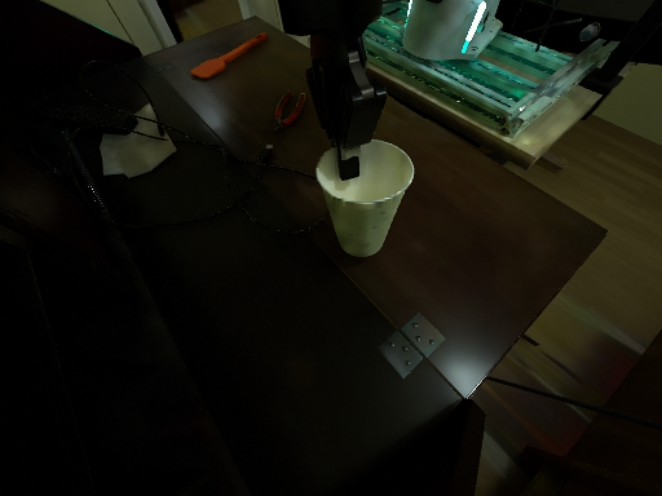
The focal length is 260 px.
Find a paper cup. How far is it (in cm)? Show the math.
Position in the image: (358, 217)
Endpoints: (328, 209), (412, 179)
Apparent size = √((412 - 328)² + (209 - 179)²) = 89 px
Physical size ≈ 8.3 cm
Depth = focal length × physical size / apparent size = 260 × 8.3 / 89 = 24.2 cm
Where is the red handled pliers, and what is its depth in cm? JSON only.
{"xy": [279, 122], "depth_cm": 50.6}
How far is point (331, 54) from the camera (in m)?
0.195
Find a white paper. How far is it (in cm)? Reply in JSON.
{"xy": [146, 151], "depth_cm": 48.0}
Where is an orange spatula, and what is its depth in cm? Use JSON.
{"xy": [208, 66], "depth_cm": 60.5}
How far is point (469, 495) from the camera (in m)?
0.180
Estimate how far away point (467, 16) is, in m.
0.471
